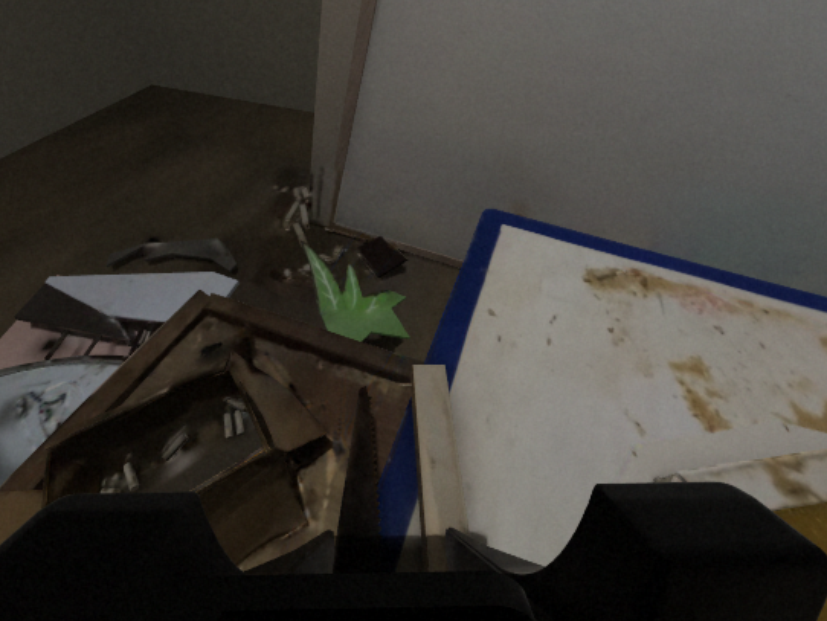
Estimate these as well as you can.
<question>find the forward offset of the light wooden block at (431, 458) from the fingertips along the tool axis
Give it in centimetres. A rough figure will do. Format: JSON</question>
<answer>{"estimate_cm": 8}</answer>
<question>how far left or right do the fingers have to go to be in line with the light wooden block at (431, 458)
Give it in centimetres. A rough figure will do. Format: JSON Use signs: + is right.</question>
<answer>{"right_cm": 3}</answer>
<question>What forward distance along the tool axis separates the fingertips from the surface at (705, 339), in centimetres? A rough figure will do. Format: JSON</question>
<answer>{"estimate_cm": 19}</answer>
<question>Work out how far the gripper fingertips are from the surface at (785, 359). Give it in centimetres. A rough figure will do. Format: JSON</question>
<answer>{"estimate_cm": 41}</answer>
